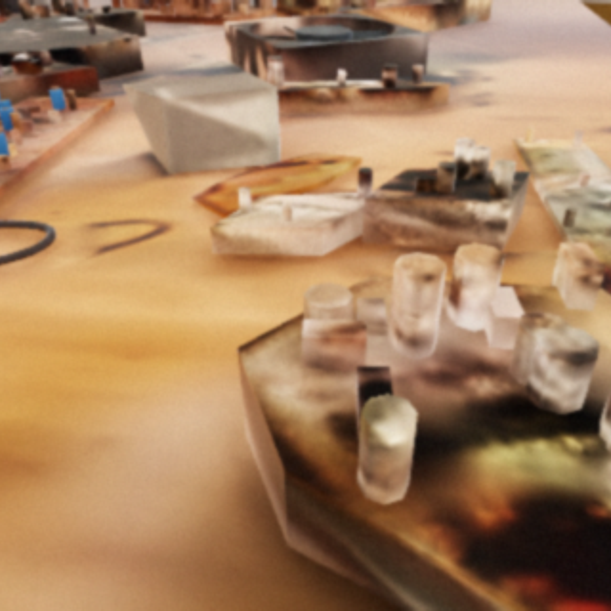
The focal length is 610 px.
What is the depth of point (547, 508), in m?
0.10
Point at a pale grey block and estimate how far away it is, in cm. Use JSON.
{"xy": [210, 134], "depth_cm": 26.5}
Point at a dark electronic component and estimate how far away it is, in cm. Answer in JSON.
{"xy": [491, 201], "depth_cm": 19.7}
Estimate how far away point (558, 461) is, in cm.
10.4
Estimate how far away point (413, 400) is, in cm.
11.2
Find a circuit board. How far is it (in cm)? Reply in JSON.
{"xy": [529, 487], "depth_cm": 9.9}
